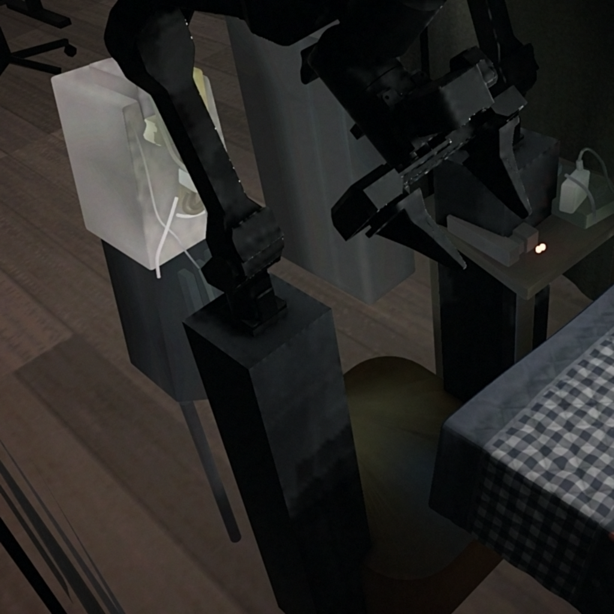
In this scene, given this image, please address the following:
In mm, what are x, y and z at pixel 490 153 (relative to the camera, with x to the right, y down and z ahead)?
(150, -126, 645)

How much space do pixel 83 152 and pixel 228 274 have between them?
40.0cm

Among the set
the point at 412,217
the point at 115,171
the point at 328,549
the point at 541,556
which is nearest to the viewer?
the point at 412,217

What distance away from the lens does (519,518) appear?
0.806 m

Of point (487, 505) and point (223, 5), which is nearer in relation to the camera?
point (223, 5)

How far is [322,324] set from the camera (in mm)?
1011

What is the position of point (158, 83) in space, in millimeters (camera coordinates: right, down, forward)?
(-154, -233, 820)

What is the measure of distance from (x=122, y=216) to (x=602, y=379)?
697mm

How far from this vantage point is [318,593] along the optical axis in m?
1.304

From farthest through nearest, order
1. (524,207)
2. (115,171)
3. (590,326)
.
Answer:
(115,171)
(590,326)
(524,207)

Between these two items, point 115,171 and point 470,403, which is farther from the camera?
point 115,171

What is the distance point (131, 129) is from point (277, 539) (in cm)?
67.2

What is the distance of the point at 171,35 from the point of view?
2.678 feet

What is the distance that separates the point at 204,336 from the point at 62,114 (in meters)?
0.431

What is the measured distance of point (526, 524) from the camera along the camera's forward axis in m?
0.802

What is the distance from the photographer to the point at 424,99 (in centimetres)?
56.3

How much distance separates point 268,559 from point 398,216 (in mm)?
922

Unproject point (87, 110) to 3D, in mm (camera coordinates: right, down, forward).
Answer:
(-307, -274, 1102)

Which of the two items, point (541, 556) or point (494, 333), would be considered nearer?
point (541, 556)

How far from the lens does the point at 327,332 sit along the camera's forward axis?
102.6 cm

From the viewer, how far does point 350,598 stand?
139.3 cm

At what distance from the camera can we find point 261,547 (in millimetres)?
1364

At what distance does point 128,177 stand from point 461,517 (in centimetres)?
62.7
